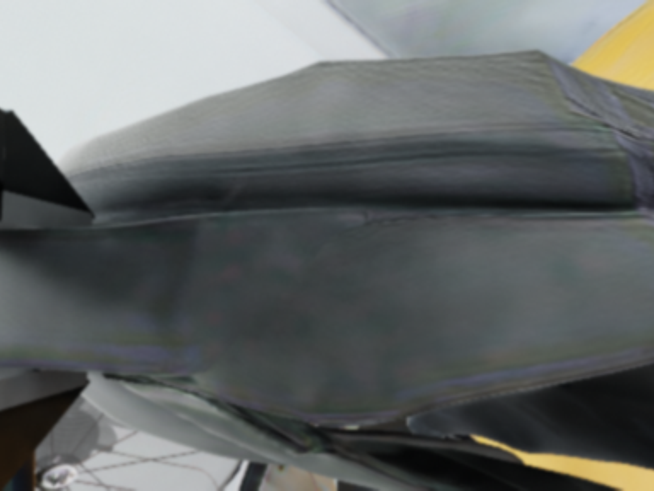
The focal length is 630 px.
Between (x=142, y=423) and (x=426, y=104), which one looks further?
(x=142, y=423)

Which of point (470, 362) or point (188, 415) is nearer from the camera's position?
point (470, 362)

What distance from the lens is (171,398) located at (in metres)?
0.151

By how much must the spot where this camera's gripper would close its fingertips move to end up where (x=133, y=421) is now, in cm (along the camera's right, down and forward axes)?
(-1.4, 6.6, 12.4)

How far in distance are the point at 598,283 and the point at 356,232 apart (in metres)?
0.045

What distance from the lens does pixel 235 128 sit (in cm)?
14.9

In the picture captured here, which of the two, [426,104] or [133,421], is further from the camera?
[133,421]

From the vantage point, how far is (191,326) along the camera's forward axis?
0.415ft

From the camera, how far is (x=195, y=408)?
5.80 inches

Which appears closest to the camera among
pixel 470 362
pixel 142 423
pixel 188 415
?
pixel 470 362

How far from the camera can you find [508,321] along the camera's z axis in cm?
11.0

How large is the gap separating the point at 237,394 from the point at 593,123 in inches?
3.44

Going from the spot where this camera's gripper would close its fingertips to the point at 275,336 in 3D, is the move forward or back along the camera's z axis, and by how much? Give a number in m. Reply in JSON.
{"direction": "back", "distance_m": 0.039}

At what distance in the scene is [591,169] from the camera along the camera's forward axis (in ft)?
0.391

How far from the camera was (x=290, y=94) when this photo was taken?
14.3cm

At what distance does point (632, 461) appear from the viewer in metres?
0.430

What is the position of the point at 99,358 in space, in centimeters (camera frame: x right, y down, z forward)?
(-4.7, 2.3, 12.9)

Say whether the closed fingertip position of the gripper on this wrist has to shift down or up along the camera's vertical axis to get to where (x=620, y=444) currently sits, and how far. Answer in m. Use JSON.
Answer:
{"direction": "down", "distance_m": 0.116}

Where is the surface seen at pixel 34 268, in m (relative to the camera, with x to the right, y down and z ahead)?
(-0.062, 0.005, 0.133)

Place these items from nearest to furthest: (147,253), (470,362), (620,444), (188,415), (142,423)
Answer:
(470,362) < (147,253) < (188,415) < (142,423) < (620,444)

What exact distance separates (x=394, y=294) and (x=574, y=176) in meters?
0.042

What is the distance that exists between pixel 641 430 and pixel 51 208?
0.359 m

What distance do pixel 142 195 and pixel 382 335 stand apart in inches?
3.25

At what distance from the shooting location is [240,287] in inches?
4.91

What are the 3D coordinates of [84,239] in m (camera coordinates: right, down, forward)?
(-0.051, -0.001, 0.133)

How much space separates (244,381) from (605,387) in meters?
0.254

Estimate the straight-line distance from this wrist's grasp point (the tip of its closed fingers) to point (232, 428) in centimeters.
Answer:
6.1
